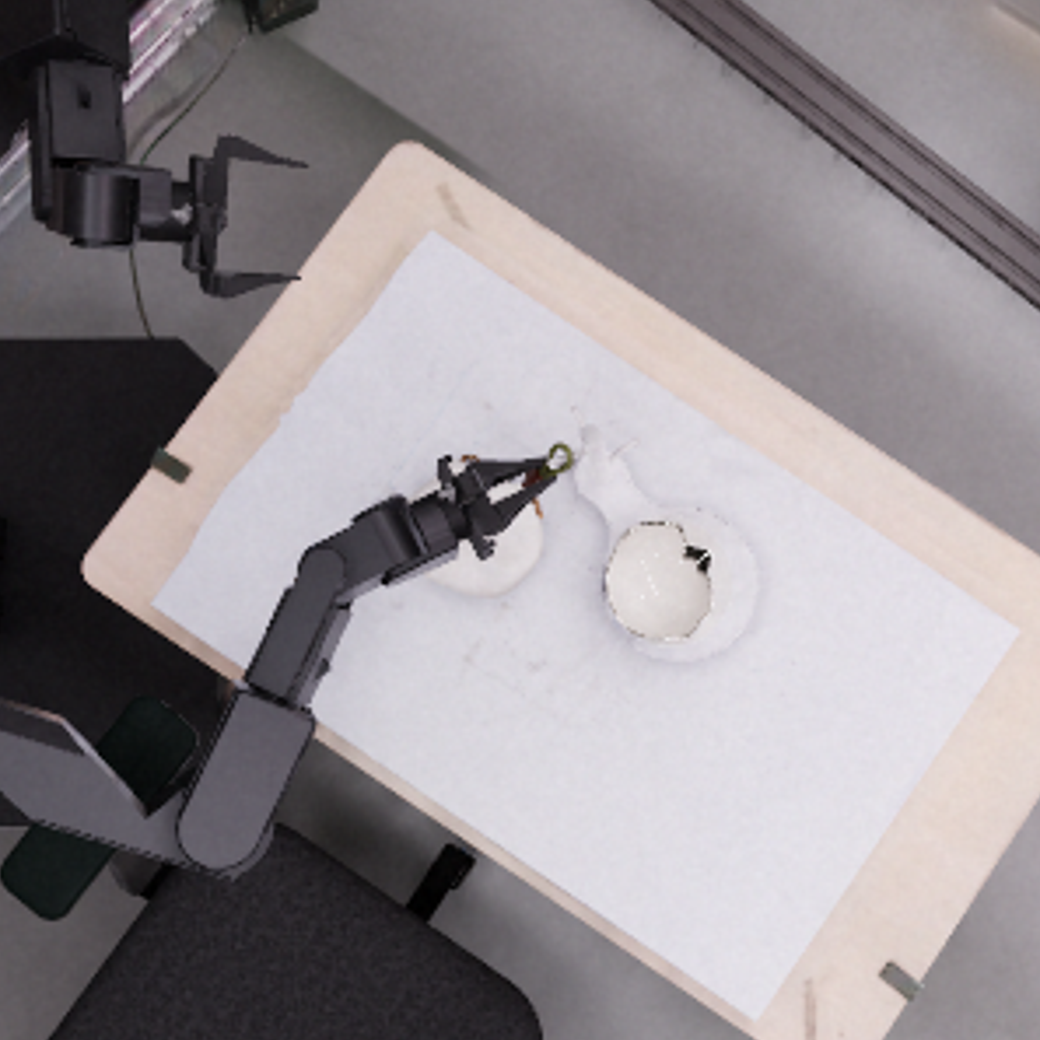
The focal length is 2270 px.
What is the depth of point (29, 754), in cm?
210.2
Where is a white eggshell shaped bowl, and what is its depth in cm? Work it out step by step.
Position in the image: (670, 572)
Edges: (668, 515), (668, 647)
Size in the image = 647 - 515 = 132 px
Real size: about 13.7 cm
Distance = focal length * real size / size in the image = 2270 * 13.7 / 132 = 235.6 cm
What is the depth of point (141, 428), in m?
2.848
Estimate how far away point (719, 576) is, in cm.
236.7
